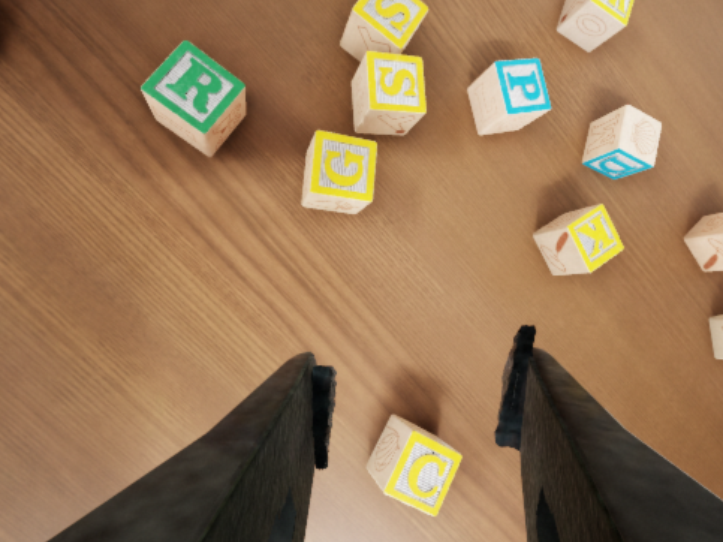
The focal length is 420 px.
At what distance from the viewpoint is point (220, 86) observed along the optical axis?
0.594ft

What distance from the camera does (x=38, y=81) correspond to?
191 mm

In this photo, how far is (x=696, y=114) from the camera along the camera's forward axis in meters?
0.29

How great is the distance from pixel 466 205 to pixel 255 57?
0.14m

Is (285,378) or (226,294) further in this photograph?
(226,294)

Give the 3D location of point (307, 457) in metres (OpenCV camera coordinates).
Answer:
(-0.010, 0.035, 0.083)

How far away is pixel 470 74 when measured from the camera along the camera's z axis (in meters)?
0.25

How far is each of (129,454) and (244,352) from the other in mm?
62

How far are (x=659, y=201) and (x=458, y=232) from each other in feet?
0.52

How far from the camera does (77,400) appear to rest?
0.616ft

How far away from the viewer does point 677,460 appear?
0.883 ft

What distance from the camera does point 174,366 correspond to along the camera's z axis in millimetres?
198

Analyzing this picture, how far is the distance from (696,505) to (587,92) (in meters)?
0.29

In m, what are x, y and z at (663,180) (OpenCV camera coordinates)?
(0.212, -0.064, 0.282)

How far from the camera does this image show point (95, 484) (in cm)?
18.8

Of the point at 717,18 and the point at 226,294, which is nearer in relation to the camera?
the point at 226,294

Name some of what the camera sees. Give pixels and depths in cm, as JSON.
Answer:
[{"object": "wooden block", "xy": [612, 139], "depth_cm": 24.2}]

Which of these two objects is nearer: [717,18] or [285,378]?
[285,378]
